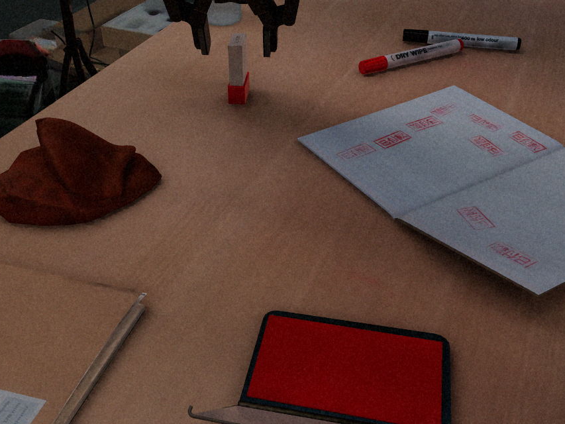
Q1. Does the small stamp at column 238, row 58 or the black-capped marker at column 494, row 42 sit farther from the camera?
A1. black-capped marker

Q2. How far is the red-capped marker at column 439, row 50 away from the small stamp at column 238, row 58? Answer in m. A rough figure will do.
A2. 0.27

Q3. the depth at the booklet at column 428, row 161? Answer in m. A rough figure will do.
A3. 0.62

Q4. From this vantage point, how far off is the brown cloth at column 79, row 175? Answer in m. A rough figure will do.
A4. 0.55

